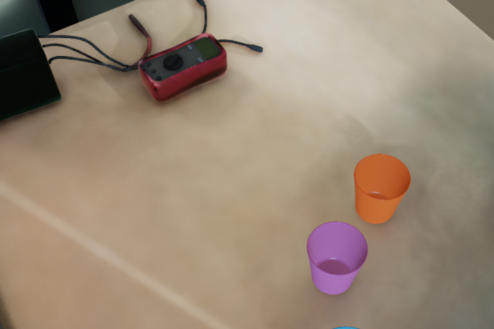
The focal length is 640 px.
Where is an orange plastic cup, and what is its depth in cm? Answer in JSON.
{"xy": [374, 184], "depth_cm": 95.4}
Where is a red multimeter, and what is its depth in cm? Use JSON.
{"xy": [210, 65], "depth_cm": 106.0}
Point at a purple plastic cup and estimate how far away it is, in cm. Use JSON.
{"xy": [339, 247], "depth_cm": 88.2}
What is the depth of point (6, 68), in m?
0.97
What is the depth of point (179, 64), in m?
1.05
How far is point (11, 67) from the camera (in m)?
0.97
